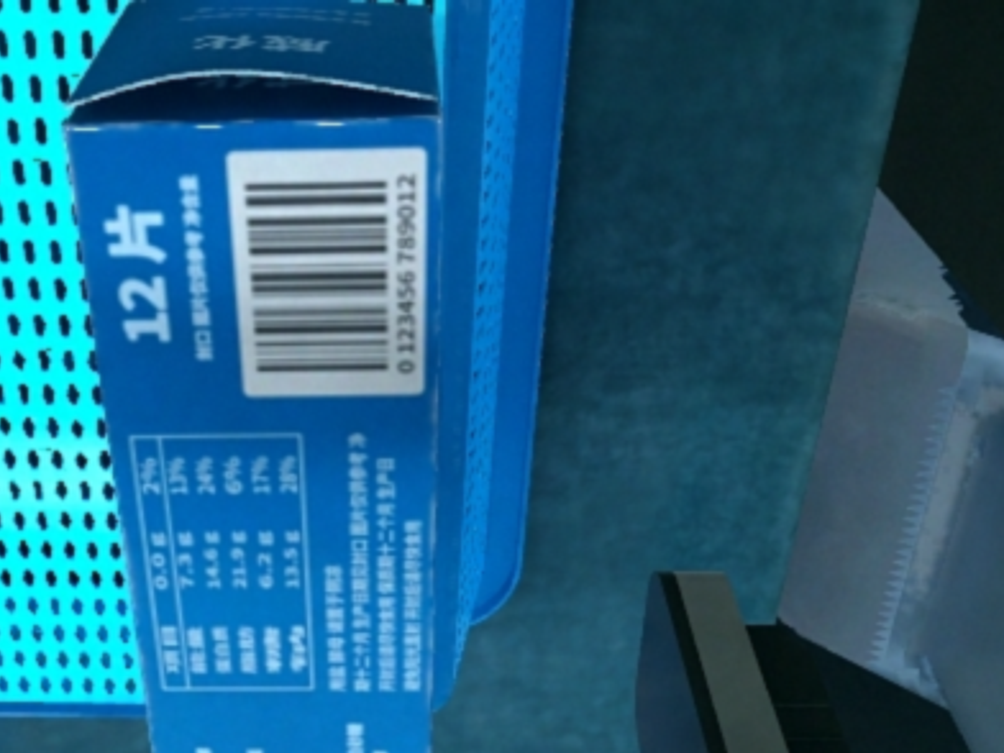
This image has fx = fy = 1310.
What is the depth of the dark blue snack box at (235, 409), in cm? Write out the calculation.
True size ≈ 4.7 cm
Edge pixels: (102, 409), (437, 409)
Size in the image = 437 - 102 = 335 px
Depth = focal length * true size / size in the image = 1310 * 4.7 / 335 = 18.4 cm
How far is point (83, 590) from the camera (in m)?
0.444
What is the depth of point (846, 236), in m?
0.486
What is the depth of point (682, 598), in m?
0.124
